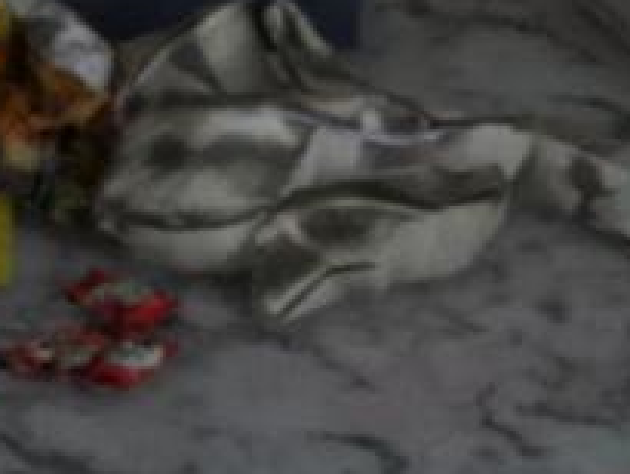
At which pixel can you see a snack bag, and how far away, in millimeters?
(29, 121), 2754 millimeters

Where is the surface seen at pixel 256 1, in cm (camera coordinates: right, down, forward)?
(-3.2, -12.7, 282.2)

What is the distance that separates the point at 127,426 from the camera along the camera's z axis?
2500 mm

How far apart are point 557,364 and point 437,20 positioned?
0.459 m

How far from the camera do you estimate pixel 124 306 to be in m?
2.600

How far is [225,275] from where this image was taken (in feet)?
8.731

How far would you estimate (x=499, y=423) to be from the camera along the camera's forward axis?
2510 mm

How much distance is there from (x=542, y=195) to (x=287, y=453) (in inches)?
12.41

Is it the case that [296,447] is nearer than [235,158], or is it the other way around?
[296,447]

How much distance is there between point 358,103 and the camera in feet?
8.883

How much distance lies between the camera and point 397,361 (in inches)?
101.21

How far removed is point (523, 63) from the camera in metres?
2.928

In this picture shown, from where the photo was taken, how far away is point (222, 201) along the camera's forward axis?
2.645 m

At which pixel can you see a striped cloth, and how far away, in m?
(385, 204), 2.633 m

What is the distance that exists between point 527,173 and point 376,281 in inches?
6.01

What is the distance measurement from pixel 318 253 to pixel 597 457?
21.6 cm

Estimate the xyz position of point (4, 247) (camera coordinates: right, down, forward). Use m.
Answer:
(-0.160, 0.006, 2.684)

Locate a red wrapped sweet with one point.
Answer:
[118,293]
